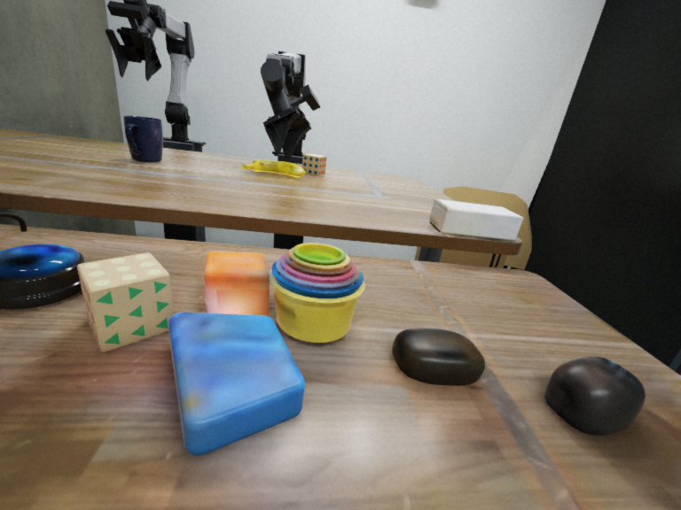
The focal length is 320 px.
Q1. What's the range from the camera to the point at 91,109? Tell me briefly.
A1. About 1.568 metres.

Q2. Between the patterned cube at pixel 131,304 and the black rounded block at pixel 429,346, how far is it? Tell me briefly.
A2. Close to 0.250 metres.

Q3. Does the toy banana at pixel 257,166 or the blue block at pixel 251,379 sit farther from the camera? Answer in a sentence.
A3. The toy banana is further away.

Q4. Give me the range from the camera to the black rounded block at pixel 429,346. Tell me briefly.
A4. Depth: 0.275 metres.

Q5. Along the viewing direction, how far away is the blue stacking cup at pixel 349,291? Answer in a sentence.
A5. The depth is 0.283 metres.

